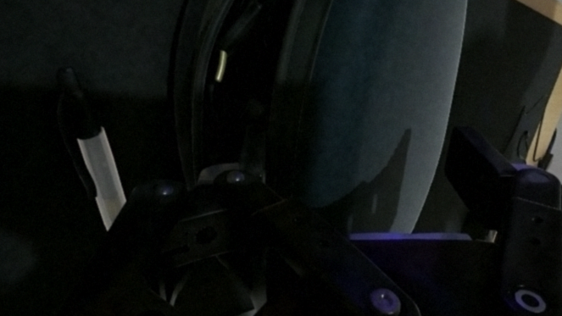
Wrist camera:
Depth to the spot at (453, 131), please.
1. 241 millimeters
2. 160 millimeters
2

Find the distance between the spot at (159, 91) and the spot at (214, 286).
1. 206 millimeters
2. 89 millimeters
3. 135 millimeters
3

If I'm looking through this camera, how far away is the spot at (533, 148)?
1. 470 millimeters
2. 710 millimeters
2

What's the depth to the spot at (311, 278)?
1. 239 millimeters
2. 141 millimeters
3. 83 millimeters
3

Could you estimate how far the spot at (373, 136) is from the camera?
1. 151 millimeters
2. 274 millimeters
1

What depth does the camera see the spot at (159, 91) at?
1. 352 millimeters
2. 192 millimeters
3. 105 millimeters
2

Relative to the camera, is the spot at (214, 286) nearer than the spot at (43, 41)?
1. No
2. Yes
1

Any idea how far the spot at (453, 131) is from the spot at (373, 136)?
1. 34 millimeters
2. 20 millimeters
1

